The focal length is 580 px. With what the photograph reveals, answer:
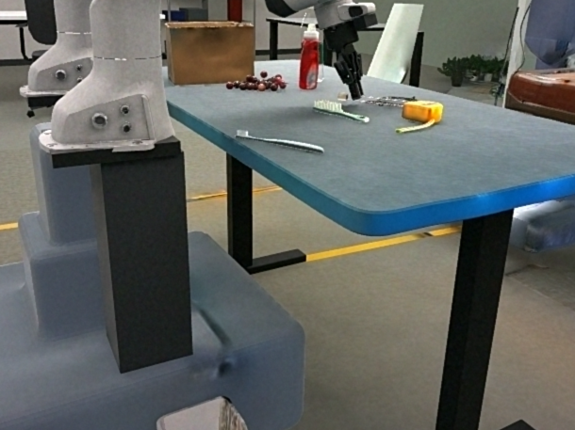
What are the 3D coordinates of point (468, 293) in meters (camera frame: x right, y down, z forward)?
(0.341, 0.148, 1.100)

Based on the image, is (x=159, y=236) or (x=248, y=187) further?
(x=248, y=187)

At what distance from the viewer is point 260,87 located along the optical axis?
5.026 feet

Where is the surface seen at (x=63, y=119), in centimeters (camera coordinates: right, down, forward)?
(-35.3, -15.0, 91.2)

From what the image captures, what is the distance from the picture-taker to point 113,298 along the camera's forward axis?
1.034 metres

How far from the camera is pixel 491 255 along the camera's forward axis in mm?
1078

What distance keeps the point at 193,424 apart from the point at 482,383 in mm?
590

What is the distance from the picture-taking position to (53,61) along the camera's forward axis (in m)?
1.328

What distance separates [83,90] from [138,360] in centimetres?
50.8

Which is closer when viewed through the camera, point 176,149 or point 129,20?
point 129,20

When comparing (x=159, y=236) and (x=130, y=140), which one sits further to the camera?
(x=159, y=236)

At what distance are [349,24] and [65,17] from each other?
0.649 m

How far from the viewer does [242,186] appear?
6.699 feet

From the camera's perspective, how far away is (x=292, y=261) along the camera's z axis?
2.253m

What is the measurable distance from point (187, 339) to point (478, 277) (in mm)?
566

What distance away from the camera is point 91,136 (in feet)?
3.057

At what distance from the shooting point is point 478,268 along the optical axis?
107.2 cm
